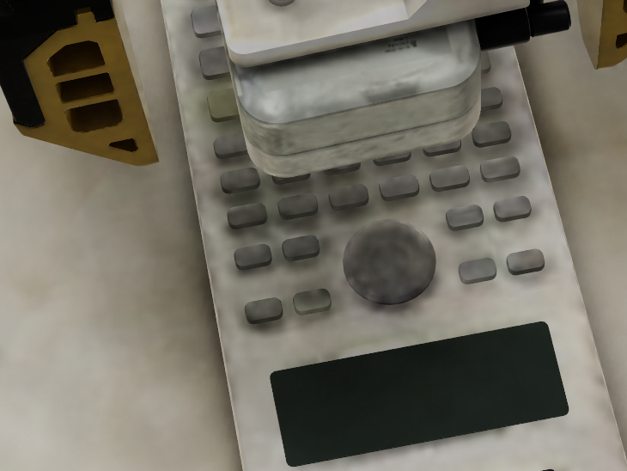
The estimated depth of the point at (496, 294) from the camera is 569 mm.
Relative to the camera, the point at (464, 122) sits at a depth of 461 mm.
The point at (406, 174) has a depth from the camera of 583 mm.
The distance from the point at (464, 122) to the point at (93, 11) is 87 mm.
Subtracting the depth of the point at (315, 3) from that of the point at (169, 204) gives 149 mm.
